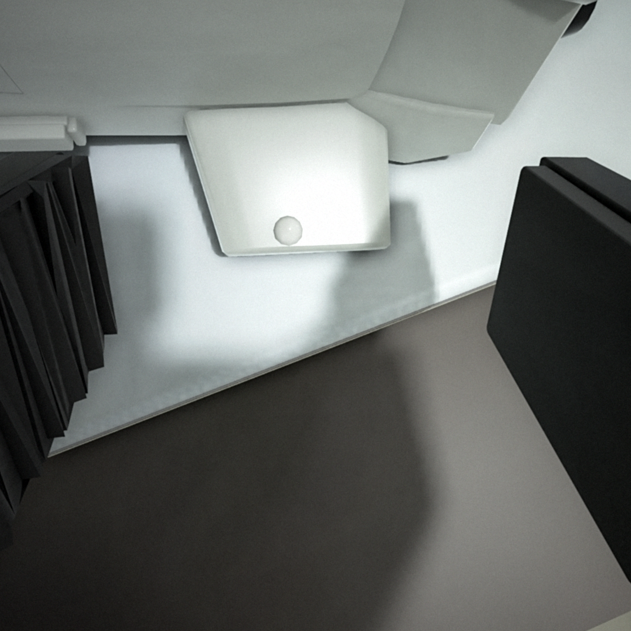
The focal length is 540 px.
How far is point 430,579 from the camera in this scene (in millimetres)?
132

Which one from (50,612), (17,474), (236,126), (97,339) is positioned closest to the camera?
(17,474)

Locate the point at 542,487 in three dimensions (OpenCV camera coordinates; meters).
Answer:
(0.058, 0.044, 0.136)

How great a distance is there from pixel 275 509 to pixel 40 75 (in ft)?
0.344

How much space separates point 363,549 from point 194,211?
91 mm

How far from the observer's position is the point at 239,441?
136mm

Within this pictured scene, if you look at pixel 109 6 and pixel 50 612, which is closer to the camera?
pixel 109 6

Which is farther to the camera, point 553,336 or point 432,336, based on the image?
point 432,336

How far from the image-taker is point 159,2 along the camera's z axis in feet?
0.238

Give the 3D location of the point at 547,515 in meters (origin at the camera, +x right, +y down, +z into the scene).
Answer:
(0.058, 0.051, 0.135)

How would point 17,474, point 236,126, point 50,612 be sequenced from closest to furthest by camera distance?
point 17,474
point 236,126
point 50,612

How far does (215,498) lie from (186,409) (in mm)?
24

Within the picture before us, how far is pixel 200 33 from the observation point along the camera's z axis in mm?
78

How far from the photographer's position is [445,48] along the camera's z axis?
8.9 cm

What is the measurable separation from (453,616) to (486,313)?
7.6 cm

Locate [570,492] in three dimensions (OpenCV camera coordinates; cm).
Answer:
(6.5, 4.5, 13.6)

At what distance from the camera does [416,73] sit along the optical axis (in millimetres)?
95

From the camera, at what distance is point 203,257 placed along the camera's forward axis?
0.118 meters

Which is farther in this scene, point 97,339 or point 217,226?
point 217,226

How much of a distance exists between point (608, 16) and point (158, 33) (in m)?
0.110

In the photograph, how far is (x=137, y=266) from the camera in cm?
11.8

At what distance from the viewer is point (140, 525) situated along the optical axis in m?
0.132

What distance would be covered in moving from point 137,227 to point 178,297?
0.061 ft
